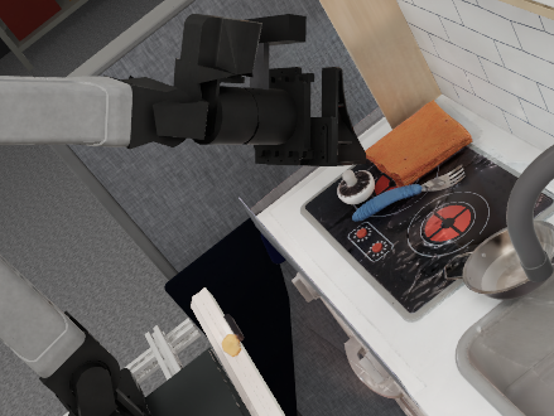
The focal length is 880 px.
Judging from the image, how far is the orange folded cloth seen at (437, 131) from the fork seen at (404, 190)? 100 mm
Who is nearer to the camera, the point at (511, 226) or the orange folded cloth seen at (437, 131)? the point at (511, 226)
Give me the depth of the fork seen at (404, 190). 980 mm
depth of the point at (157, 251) 1181 mm
